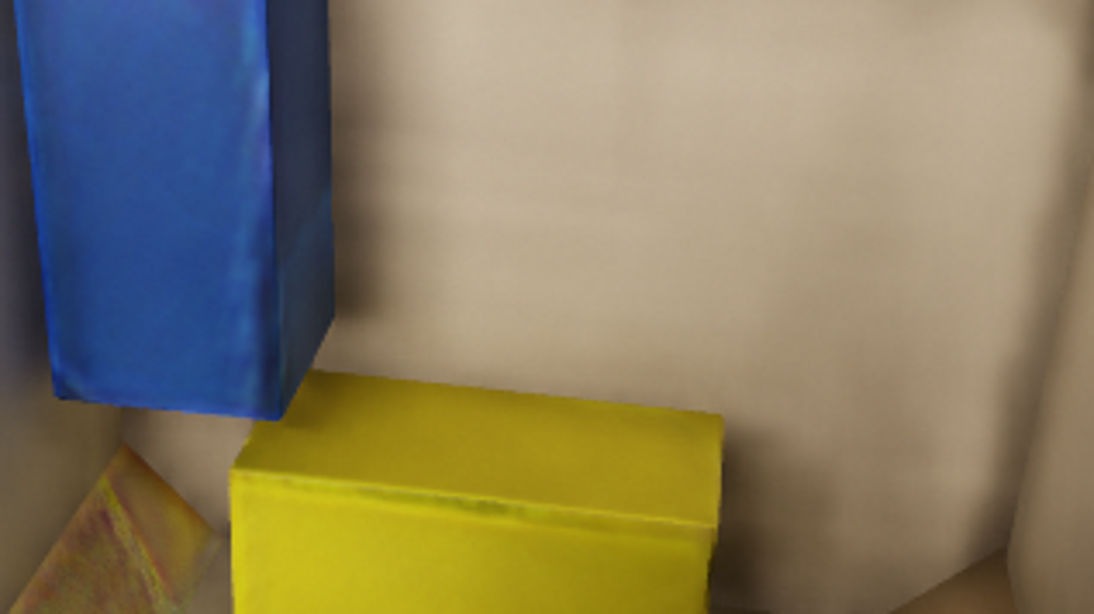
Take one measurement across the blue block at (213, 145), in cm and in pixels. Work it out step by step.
True size ≈ 3.8 cm
Edges: (28, 150), (330, 143)
Size in pixels = √((330 − 28)² + (150 − 143)²) = 302 px
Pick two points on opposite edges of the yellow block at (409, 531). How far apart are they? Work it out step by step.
True size ≈ 5.9 cm
Edges: (231, 512), (713, 565)
Size in pixels = √((713 − 231)² + (565 − 512)²) = 485 px
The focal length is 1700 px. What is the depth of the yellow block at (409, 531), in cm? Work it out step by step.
Distance from the camera = focal length × true size / size in pixels = 1700 × 5.9 / 485 = 20.7 cm
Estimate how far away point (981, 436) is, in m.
0.219
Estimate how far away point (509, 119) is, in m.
0.211
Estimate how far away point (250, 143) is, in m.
0.187
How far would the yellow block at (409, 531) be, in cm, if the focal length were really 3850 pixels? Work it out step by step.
Distance from the camera = focal length × true size / size in pixels = 3850 × 5.9 / 485 = 46.8 cm
